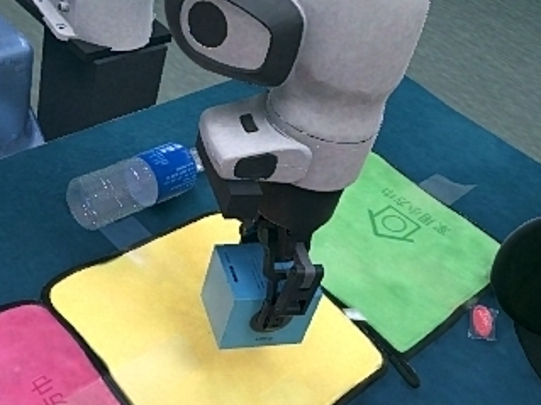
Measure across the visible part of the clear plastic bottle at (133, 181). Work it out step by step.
True span ≈ 6.1 cm
Endpoints: (125, 159), (144, 208)
Span in pixels = √((144 - 125)² + (208 - 159)²) = 53 px
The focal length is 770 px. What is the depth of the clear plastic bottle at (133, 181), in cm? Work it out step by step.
Depth = focal length · true span / span in pixels = 770 · 6.1 / 53 = 88.6 cm
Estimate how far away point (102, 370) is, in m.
0.758
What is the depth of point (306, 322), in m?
0.719
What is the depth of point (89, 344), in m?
0.773
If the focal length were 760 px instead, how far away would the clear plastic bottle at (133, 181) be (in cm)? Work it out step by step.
Depth = focal length · true span / span in pixels = 760 · 6.1 / 53 = 87.5 cm
